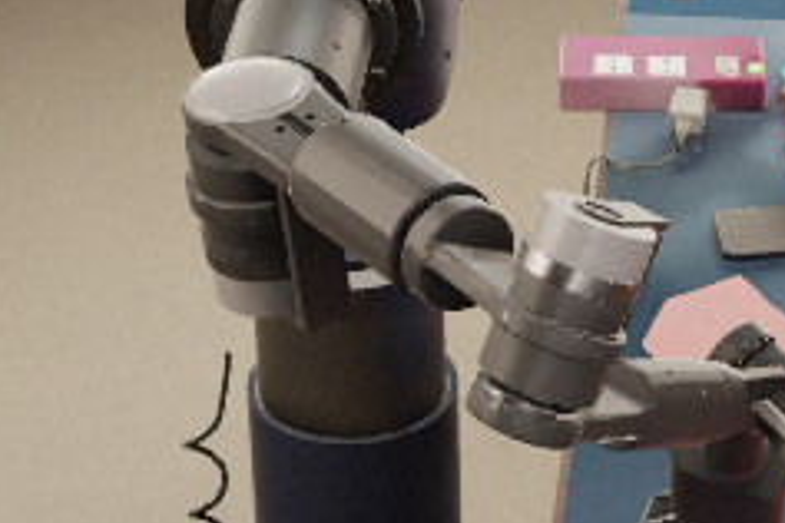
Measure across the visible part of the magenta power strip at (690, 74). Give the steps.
Actual span: about 19.9 cm
Endpoints: (560, 74), (765, 74)
Span in pixels = 765 - 560 = 205 px
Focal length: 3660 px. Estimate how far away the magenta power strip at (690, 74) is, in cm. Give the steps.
Distance from the camera = focal length * actual span / span in pixels = 3660 * 19.9 / 205 = 355.3 cm
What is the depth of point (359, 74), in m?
2.638
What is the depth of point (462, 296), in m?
2.322
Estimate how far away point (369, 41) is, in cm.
268.5
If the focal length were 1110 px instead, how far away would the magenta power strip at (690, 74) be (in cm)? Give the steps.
Distance from the camera = focal length * actual span / span in pixels = 1110 * 19.9 / 205 = 107.8 cm
